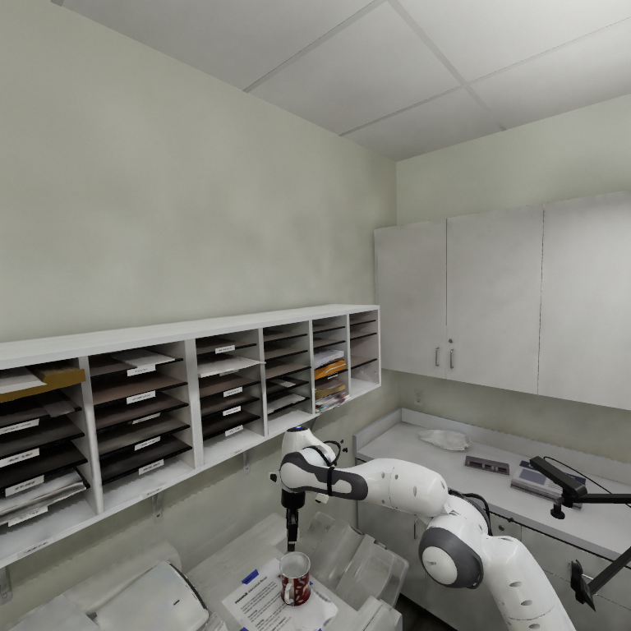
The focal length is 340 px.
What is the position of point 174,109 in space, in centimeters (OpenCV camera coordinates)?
(-50.2, -73.3, 119.6)

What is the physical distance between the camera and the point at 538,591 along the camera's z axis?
0.610 metres

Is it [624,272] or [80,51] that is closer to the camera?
[80,51]

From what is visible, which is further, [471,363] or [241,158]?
[471,363]

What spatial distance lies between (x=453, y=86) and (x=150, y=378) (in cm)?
164.7

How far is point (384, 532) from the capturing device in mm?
2001

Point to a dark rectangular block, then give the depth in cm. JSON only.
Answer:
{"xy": [495, 467], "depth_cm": 184.0}

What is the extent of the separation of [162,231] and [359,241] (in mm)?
1208

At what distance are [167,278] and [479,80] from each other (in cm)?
148.2

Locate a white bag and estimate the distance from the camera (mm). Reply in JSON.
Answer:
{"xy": [441, 439], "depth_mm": 2113}

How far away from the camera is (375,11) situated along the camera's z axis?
3.326 feet

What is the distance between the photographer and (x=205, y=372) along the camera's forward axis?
97.3 cm

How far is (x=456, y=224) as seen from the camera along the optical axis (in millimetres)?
1811

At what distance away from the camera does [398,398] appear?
99.12 inches

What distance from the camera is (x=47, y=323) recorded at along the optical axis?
0.956 metres

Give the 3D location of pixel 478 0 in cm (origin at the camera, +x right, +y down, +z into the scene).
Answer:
(47.9, -92.5, 98.6)

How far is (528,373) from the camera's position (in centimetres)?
165.3

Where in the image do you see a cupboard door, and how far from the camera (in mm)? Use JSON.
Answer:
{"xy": [480, 275], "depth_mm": 1757}

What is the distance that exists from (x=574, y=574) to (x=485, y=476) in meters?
1.030

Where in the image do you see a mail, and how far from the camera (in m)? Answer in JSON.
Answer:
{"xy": [221, 365], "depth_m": 1.076}

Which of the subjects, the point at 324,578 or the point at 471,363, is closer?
the point at 324,578
